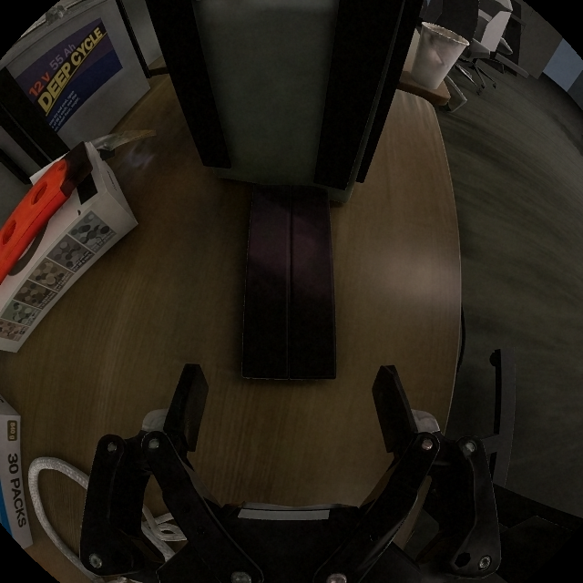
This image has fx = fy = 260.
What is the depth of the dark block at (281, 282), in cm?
18.7
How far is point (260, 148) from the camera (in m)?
0.177
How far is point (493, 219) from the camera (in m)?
0.931
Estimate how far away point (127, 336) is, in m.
0.184
